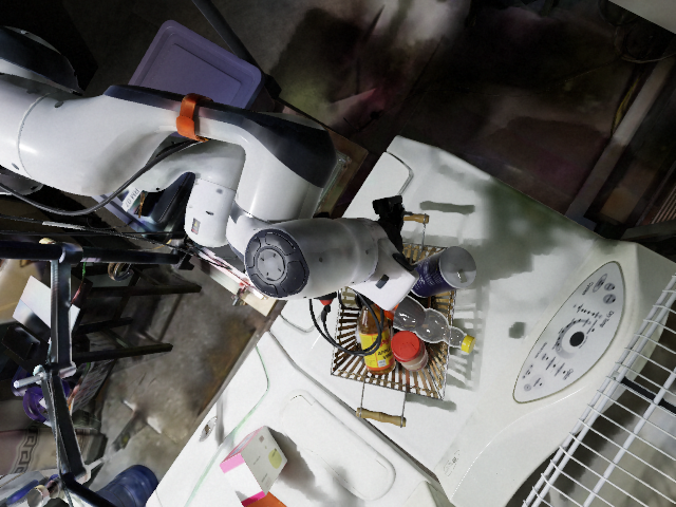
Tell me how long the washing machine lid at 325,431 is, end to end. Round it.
Approximately 34 centimeters.
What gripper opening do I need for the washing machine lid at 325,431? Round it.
I'd say 12 centimeters.
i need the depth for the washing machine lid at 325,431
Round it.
87 centimeters or so.
